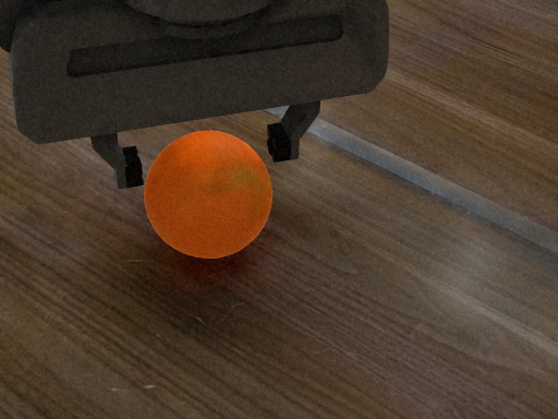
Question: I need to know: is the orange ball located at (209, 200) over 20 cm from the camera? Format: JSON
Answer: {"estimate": true}

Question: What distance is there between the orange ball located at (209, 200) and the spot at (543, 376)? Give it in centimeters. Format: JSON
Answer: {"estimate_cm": 20.9}

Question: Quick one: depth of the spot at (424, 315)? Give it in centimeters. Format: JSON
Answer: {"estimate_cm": 52.8}

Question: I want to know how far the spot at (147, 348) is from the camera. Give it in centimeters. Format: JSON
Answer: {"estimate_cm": 50.7}

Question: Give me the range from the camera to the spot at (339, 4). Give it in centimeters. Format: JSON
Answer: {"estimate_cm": 45.0}

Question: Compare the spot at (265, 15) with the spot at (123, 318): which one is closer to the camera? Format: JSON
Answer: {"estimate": "spot at (265, 15)"}

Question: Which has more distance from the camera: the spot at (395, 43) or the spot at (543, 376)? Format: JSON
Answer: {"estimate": "spot at (395, 43)"}

